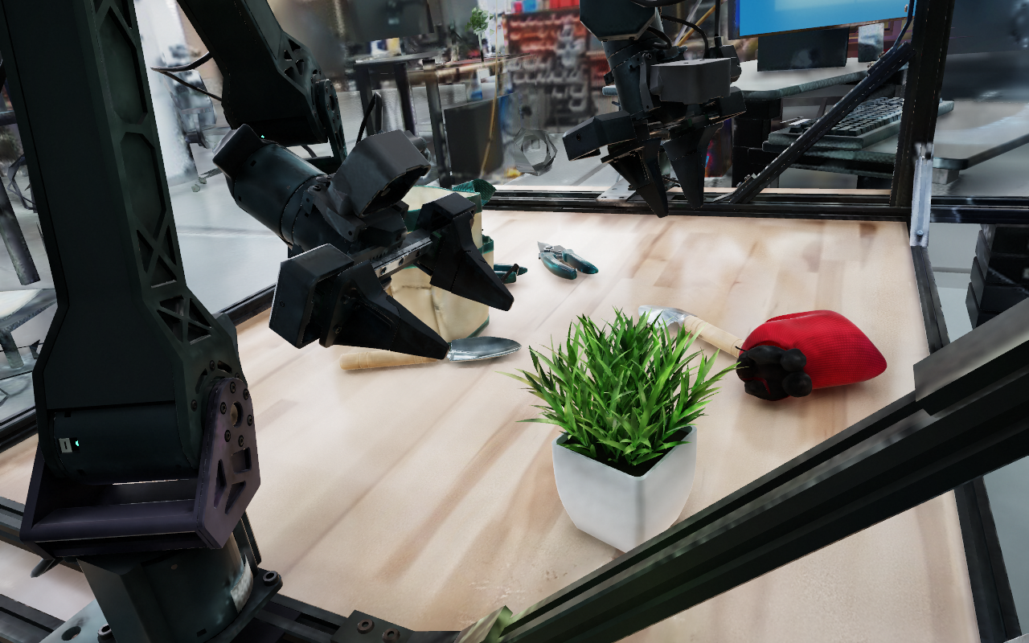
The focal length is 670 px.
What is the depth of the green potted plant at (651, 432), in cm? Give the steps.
Real size ≈ 12.6 cm
Opposite edges: (587, 320), (688, 497)
Size in pixels = √((688 − 587)² + (497 − 320)²) = 204 px
Distance from the camera = focal length × real size / size in pixels = 670 × 12.6 / 204 = 41.4 cm
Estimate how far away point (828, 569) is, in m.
0.38
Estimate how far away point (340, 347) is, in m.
0.72
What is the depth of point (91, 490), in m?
0.33
